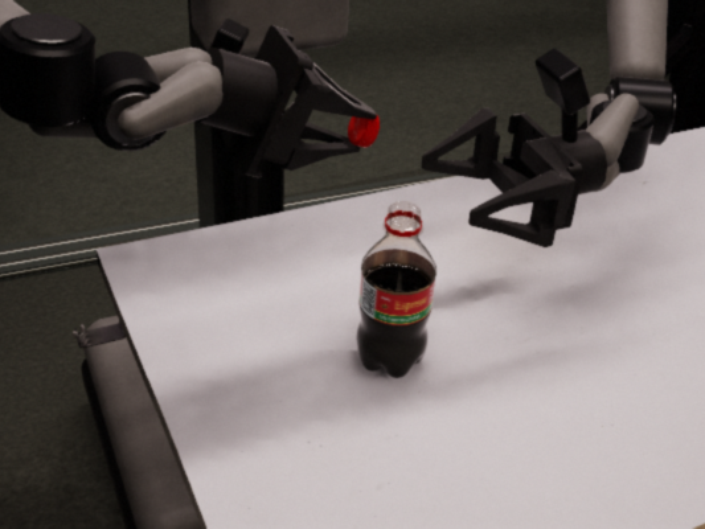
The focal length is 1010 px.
| depth at the red bottle cap at <360, 138> | 32.1 inches |
| depth at point <332, 504> | 29.7 inches |
| point <126, 270> depth | 38.1 inches |
| the red bottle cap at <360, 138> / point <332, 504> distance | 11.4 inches |
| distance camera to point <447, 93> | 107.9 inches |
| point <117, 73> range from camera | 27.6 inches |
| point <72, 197> distance to camera | 88.6 inches |
| more remote of point <398, 106> and point <464, 333> | Point <398, 106> |
